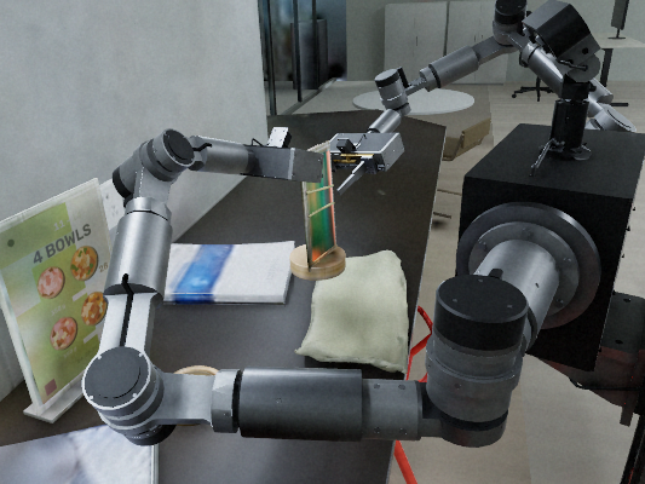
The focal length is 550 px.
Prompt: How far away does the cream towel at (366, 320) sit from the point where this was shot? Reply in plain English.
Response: 99.7 centimeters from the camera.

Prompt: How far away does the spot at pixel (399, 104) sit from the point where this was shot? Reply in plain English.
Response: 121.3 centimeters from the camera.

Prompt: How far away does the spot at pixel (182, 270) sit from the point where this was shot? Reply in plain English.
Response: 115.8 centimeters from the camera.

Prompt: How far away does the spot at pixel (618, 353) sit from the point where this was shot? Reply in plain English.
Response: 72.5 centimeters from the camera.

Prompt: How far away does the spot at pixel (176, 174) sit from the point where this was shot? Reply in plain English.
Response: 65.1 centimeters from the camera.

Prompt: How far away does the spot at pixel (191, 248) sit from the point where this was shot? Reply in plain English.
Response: 124.7 centimeters from the camera.

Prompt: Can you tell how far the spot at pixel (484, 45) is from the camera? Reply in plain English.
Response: The depth is 121.4 centimeters.

